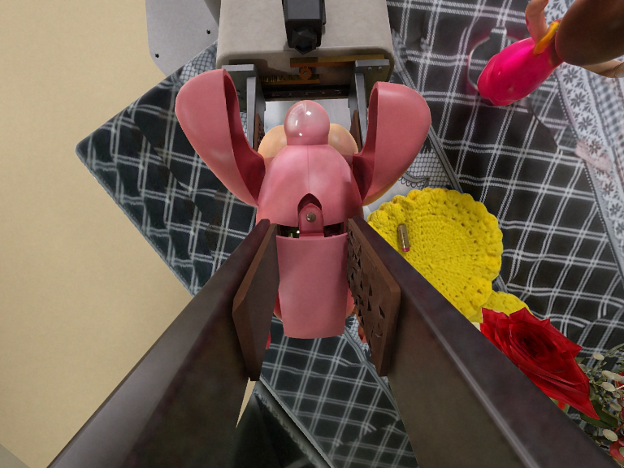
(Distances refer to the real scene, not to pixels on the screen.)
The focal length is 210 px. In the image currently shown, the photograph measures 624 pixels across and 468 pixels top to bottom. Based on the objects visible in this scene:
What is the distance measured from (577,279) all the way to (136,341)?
1.927 metres

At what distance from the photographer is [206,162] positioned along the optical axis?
6.9cm

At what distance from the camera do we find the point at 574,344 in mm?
230

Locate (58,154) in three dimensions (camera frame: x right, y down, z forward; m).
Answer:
(-1.296, -0.404, 1.053)

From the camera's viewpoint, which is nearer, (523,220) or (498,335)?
(498,335)

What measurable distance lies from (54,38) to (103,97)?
0.298 metres

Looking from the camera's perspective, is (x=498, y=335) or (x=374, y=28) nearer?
(x=374, y=28)

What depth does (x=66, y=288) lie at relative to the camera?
1206 millimetres

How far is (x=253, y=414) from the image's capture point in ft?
1.656

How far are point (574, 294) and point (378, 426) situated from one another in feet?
1.611

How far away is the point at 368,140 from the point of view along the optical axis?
2.98 inches

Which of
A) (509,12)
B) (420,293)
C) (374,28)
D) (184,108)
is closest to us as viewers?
(420,293)

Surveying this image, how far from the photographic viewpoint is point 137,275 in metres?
1.193

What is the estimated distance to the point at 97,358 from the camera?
4.286 ft

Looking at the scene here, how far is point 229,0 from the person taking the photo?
17.3 cm

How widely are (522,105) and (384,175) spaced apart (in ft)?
1.509

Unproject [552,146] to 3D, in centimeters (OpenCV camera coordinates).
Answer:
(40.9, -14.8, 35.0)
